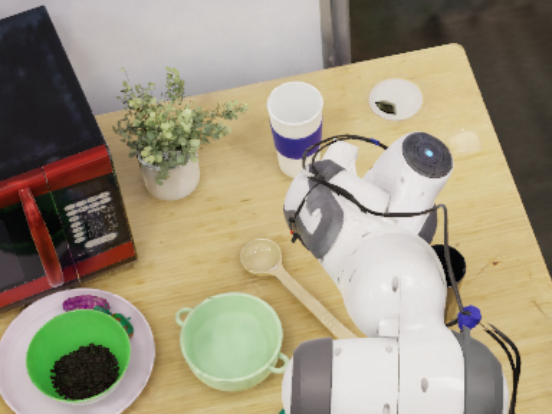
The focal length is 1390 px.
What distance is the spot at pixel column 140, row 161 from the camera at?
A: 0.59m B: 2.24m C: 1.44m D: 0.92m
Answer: B
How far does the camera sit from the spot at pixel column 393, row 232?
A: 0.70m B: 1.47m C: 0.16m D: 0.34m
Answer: B
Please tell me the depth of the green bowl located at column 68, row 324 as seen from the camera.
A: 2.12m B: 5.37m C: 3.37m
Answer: A
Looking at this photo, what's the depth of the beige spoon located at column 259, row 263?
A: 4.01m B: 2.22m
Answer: B
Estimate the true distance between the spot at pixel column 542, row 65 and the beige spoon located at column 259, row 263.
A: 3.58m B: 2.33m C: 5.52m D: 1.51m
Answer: D
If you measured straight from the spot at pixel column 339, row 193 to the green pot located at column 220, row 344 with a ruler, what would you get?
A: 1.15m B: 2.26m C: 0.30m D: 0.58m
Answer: D
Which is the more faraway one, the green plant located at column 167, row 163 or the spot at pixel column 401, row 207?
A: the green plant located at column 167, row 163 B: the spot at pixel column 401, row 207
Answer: A
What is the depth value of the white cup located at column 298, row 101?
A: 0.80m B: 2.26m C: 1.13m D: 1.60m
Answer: B
